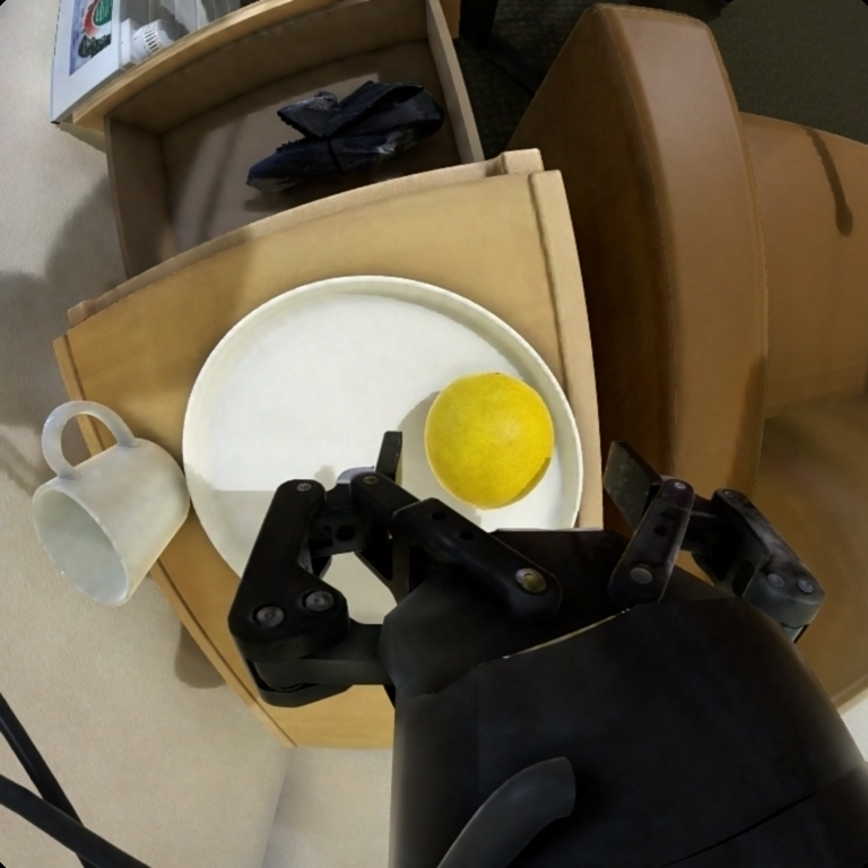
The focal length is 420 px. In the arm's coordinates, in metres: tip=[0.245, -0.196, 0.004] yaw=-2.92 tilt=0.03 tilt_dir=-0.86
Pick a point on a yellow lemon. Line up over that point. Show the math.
Yellow lemon: at (487, 453)
Spot straight below the gripper: (502, 436)
Gap right in the image ≈ -0.007 m
Gap up in the image ≈ -0.008 m
Image right, in the arm's axes = (cos(yaw), sin(yaw)) = (cos(-2.92), sin(-2.92)) = (-0.976, -0.220)
Image up, in the arm's axes = (-sin(yaw), cos(yaw)) = (0.220, -0.976)
Move = gap right · image right + gap up · image up = -0.007 · (-0.976, -0.220) + (-0.008) · (0.220, -0.976) = (0.005, 0.009) m
Goal = tip + move = (0.245, -0.196) + (0.005, 0.009) = (0.250, -0.187) m
Distance to move = √(0.005² + 0.009²) = 0.010 m
Lined up to begin with (within 0.02 m)? 0.010 < 0.02, so yes
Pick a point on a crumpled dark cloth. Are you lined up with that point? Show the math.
Crumpled dark cloth: at (401, 115)
Spot straight below the gripper: (502, 436)
Gap right in the image ≈ -0.070 m
Gap up in the image ≈ 0.205 m
Image right, in the arm's axes = (cos(yaw), sin(yaw)) = (cos(-2.92), sin(-2.92)) = (-0.976, -0.220)
Image up, in the arm's axes = (-sin(yaw), cos(yaw)) = (0.220, -0.976)
Move = gap right · image right + gap up · image up = -0.070 · (-0.976, -0.220) + 0.205 · (0.220, -0.976) = (0.113, -0.185) m
Goal = tip + move = (0.245, -0.196) + (0.113, -0.185) = (0.358, -0.381) m
Distance to move = √(0.113² + (-0.185)²) = 0.217 m
Lined up (within 0.02 m)? 0.217 ≥ 0.02, so no
